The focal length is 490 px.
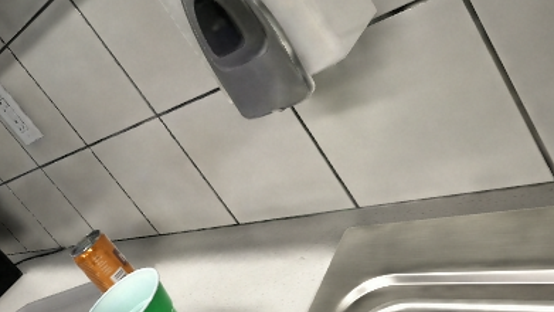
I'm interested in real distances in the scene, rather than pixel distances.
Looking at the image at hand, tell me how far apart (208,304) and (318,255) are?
15.1 cm

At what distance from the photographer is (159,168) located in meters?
0.720

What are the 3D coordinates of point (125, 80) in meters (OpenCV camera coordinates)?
(-0.203, -0.101, 0.626)

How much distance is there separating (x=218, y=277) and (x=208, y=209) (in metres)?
0.121

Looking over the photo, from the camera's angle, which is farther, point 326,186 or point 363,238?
point 326,186

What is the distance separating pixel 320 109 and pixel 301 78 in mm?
155

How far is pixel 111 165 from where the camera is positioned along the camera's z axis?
30.61 inches

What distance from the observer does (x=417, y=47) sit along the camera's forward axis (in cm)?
43.2

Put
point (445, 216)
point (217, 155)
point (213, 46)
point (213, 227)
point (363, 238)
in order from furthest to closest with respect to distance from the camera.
point (213, 227) → point (217, 155) → point (363, 238) → point (445, 216) → point (213, 46)

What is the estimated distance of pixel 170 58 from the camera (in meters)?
0.566

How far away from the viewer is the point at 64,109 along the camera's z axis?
29.03 inches

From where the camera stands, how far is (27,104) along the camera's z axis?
0.778m

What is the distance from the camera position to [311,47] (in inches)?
14.39

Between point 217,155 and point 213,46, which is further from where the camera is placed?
point 217,155

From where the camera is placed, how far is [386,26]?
43.1 centimetres

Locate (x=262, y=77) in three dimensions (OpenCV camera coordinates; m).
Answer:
(-0.012, -0.062, 0.378)

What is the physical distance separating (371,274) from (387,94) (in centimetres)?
17.2

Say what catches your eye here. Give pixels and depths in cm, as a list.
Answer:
- orange can [104,273]: 69.6 cm
- wall-mounted dispenser [216,10]: 35.9 cm
- green cup [131,308]: 50.3 cm
